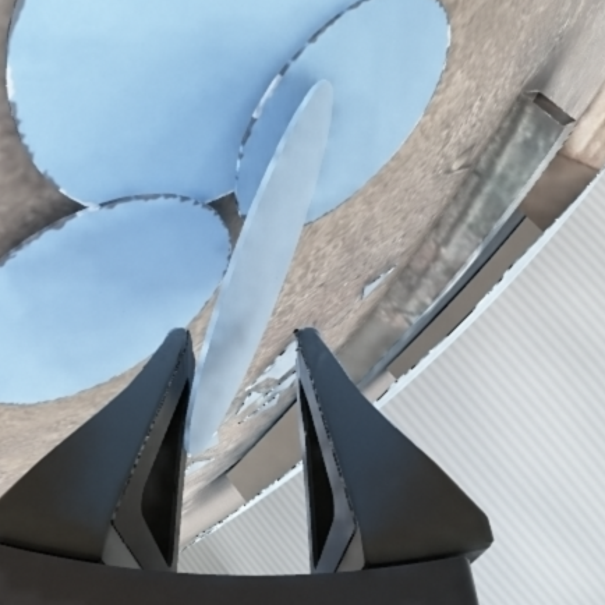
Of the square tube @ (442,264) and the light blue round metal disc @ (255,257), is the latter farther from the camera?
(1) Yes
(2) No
2

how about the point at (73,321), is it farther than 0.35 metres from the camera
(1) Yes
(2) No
2

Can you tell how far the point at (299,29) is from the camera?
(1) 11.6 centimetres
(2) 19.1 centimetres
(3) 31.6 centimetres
1

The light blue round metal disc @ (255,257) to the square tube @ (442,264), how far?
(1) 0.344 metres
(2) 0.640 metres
1

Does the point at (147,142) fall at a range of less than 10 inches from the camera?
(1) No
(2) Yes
2

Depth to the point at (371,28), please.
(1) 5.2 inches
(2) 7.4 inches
1

